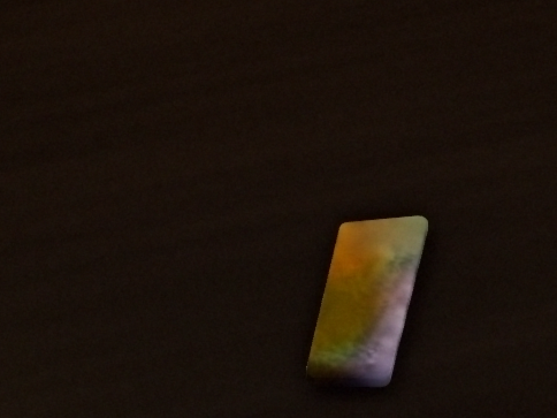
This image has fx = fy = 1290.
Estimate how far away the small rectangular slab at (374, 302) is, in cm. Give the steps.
Real size ≈ 3.4 cm
Endpoints: (324, 290), (407, 311)
Apparent size = √((407 - 324)² + (311 - 290)²) = 86 px
Distance = focal length · real size / apparent size = 1290 · 3.4 / 86 = 51.0 cm
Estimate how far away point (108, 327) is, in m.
0.513
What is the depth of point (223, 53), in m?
0.624
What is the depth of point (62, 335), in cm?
51.1
